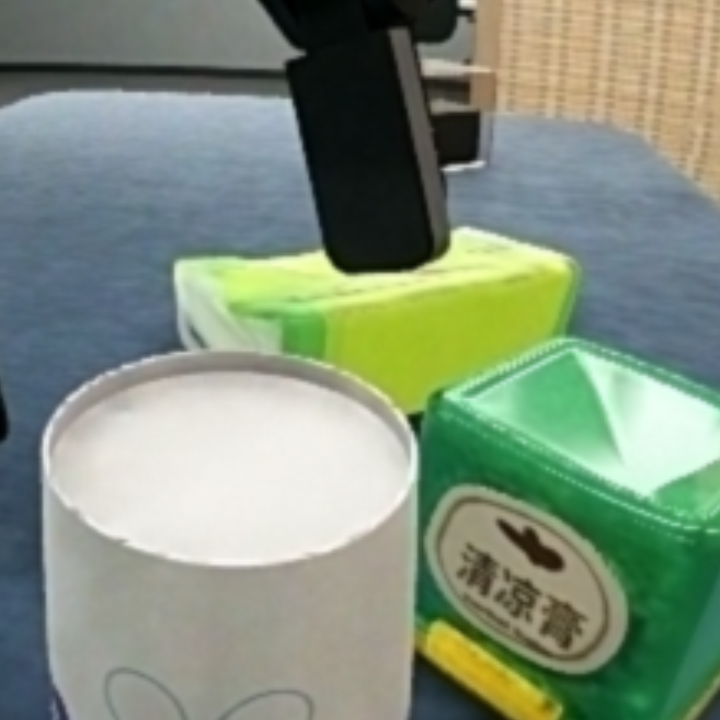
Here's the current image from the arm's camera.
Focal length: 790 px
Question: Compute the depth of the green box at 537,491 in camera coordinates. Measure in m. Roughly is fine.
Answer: 0.16 m

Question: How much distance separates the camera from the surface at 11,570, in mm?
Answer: 211 mm

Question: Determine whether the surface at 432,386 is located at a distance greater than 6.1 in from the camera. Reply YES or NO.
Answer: YES

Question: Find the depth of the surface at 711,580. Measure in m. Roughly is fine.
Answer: 0.15 m

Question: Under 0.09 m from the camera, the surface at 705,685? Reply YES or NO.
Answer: NO

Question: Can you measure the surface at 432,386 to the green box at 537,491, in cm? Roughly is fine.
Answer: 14 cm

